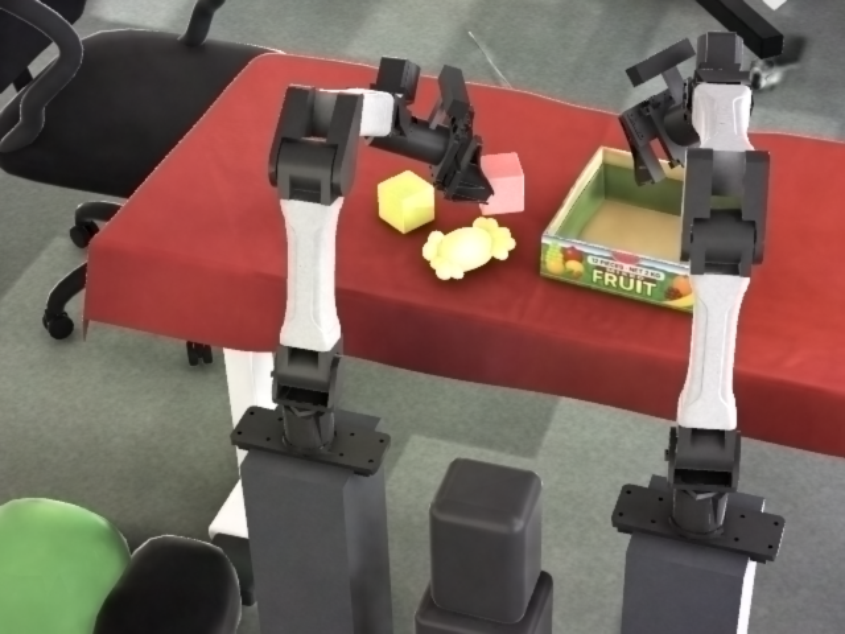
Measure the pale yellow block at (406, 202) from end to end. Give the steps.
True size ≈ 8.3 cm
Edge pixels: (394, 176), (418, 226)
Size in pixels = sqrt((418 - 394)^2 + (226 - 176)^2) = 55 px
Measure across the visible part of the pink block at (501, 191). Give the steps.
True size ≈ 8.3 cm
Edge pixels: (501, 154), (501, 213)
Size in pixels = 213 - 154 = 59 px
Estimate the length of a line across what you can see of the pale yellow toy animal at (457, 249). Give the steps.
True size ≈ 12.3 cm
Edge pixels: (430, 262), (505, 228)
Size in pixels = sqrt((505 - 430)^2 + (262 - 228)^2) = 82 px
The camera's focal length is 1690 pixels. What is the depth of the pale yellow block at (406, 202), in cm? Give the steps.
Distance = focal length * true size / size in pixels = 1690 * 8.3 / 55 = 255.0 cm
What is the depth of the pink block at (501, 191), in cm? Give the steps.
Distance = focal length * true size / size in pixels = 1690 * 8.3 / 59 = 237.7 cm
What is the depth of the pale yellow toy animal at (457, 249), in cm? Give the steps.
Distance = focal length * true size / size in pixels = 1690 * 12.3 / 82 = 253.5 cm
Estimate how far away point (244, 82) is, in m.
2.88
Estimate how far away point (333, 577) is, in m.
2.21
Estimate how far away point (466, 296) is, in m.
2.39
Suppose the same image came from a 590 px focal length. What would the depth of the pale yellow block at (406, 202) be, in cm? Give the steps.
Distance = focal length * true size / size in pixels = 590 * 8.3 / 55 = 89.0 cm
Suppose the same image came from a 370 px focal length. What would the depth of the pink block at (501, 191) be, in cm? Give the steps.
Distance = focal length * true size / size in pixels = 370 * 8.3 / 59 = 52.1 cm
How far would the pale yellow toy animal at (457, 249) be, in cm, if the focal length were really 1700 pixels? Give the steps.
Distance = focal length * true size / size in pixels = 1700 * 12.3 / 82 = 255.0 cm
